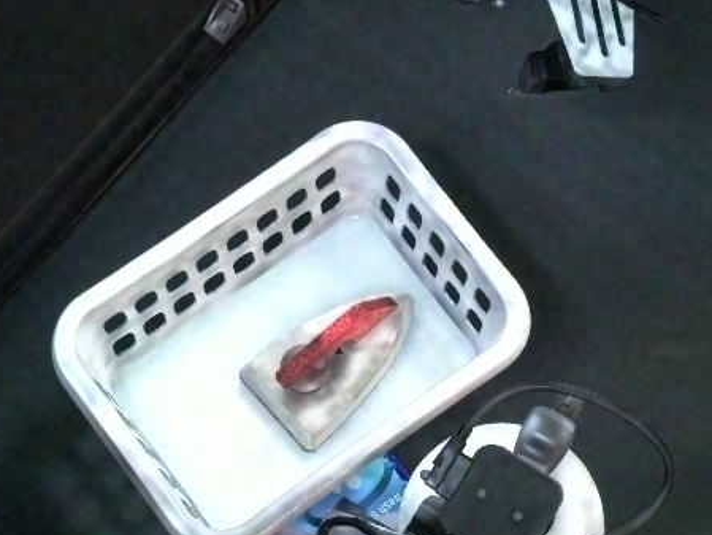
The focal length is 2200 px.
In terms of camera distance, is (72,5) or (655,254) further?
(655,254)

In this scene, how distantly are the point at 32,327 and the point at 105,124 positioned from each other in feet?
0.507

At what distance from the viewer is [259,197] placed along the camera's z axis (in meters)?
1.456

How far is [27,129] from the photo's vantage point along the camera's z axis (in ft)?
4.746

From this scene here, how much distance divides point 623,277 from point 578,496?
323 millimetres

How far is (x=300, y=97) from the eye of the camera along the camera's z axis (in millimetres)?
1599

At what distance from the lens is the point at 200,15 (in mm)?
1580

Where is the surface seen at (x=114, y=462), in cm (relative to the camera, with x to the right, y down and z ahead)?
(-16.5, 13.4, 150.9)

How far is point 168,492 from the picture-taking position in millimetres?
1388

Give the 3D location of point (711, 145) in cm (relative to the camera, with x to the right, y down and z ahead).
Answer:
(25.7, -8.8, 158.4)

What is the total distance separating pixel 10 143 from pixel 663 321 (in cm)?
46.8

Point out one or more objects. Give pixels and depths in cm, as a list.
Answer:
- iron [359,331]: 148.5 cm
- white plastic basket [240,456]: 150.6 cm

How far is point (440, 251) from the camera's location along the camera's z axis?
1559 mm

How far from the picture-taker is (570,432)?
122.1 cm

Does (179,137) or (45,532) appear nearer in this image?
(45,532)

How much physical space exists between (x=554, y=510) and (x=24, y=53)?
0.508 metres

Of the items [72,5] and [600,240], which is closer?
[72,5]

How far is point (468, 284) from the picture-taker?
147.2 cm
